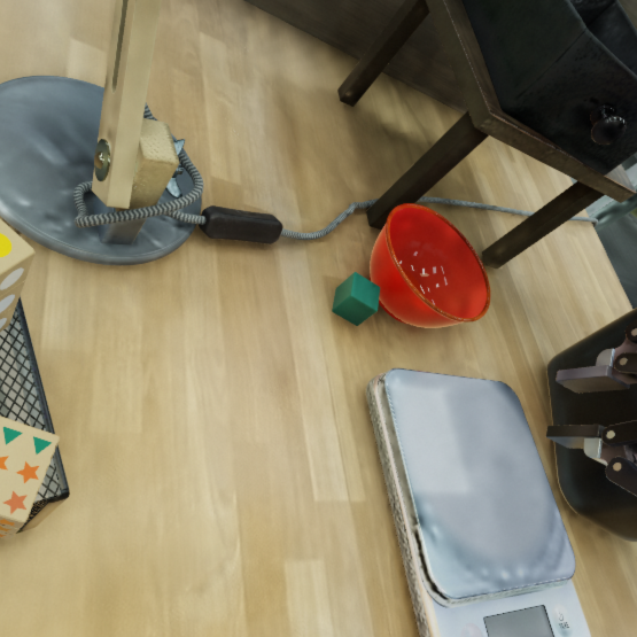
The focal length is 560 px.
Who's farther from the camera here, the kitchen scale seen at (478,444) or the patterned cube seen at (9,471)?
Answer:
kitchen scale
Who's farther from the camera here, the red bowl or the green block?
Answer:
red bowl
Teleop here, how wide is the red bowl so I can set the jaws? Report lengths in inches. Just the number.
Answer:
4.3
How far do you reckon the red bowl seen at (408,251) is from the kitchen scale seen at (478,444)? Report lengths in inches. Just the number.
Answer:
7.2
